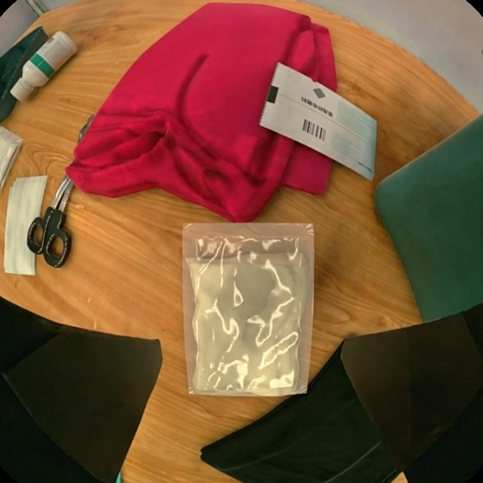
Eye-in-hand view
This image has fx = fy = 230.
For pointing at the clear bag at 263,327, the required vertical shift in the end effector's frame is down.
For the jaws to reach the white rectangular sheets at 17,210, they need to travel 23.4 cm left, 5.0 cm up and 8.1 cm forward.
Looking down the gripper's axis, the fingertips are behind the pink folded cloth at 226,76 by 9.4 cm.
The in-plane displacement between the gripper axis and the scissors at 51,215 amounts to 16.9 cm left and 4.2 cm up.
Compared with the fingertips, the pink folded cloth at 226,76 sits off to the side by 1.7 cm left.
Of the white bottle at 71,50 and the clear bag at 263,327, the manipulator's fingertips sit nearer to the clear bag.
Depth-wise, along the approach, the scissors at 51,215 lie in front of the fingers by 7.7 cm.
